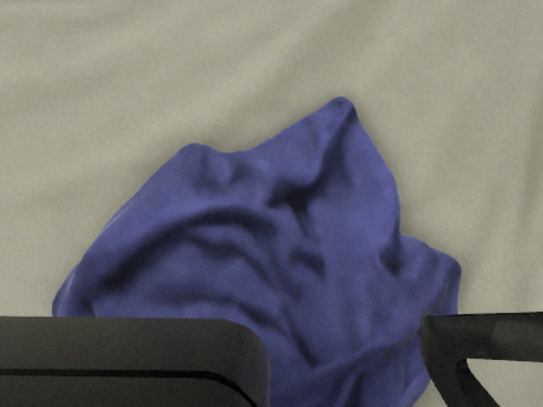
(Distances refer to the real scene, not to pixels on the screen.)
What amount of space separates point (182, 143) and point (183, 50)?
0.240 ft

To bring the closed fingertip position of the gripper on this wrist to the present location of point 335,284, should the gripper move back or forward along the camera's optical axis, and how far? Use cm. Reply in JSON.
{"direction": "forward", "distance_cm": 8.9}

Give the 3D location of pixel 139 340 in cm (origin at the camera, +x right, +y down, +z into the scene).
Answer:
(-0.9, 0.9, 2.3)

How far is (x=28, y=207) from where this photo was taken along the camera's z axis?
252 mm

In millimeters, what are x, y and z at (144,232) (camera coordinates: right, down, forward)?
(-71, 16, 183)

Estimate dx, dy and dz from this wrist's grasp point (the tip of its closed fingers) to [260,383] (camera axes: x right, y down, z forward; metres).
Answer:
(0.000, -0.030, -0.079)

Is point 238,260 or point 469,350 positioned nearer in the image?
point 469,350

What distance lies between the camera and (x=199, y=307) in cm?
17.1

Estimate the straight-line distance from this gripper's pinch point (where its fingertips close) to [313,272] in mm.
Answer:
96

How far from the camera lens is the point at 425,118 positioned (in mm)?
253

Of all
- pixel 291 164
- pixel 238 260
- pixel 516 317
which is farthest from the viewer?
pixel 291 164

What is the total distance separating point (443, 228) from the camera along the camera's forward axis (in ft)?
0.818

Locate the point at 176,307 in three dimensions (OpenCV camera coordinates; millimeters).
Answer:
(-51, 55, 175)

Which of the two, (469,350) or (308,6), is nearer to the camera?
(469,350)

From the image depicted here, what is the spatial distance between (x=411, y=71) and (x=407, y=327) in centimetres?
18.9

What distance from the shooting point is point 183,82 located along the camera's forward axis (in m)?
0.256

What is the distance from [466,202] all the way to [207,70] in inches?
8.79

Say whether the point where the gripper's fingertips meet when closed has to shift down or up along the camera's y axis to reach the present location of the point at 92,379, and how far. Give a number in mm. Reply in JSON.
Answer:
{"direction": "up", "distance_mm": 32}

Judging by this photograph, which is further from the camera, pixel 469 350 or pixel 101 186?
pixel 101 186

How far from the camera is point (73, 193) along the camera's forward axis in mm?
253

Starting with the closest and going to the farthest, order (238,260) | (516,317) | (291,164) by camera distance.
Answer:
(516,317) < (238,260) < (291,164)

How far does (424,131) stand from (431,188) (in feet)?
0.146

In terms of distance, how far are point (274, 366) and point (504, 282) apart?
19.4 centimetres

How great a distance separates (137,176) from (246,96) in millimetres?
104

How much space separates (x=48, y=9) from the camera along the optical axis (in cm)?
25.9

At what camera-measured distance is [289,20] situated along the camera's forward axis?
0.258m

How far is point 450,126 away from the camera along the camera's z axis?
25.3cm
